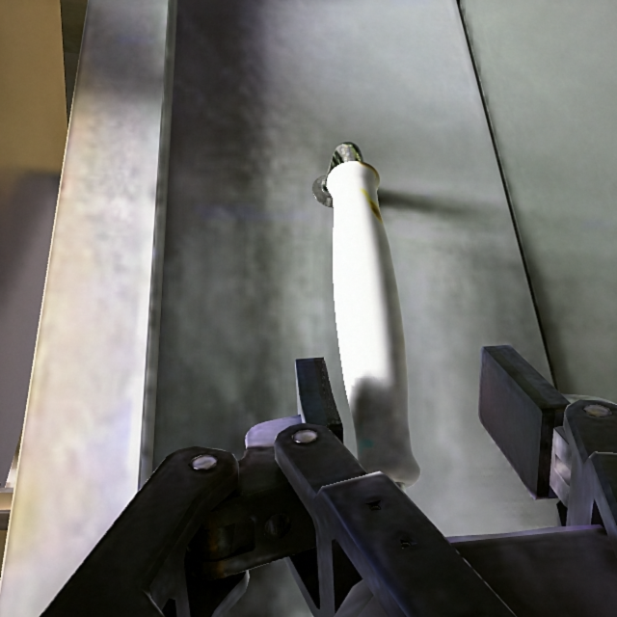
Looking through the camera, the point at (206, 40) is about 269 millimeters away.
The camera sees the point at (435, 444) at a depth of 202 millimeters.
Of the point at (285, 303) and the point at (401, 69), the camera is closer to the point at (285, 303).
The distance between the lens and the point at (540, 613) is 85 millimeters.
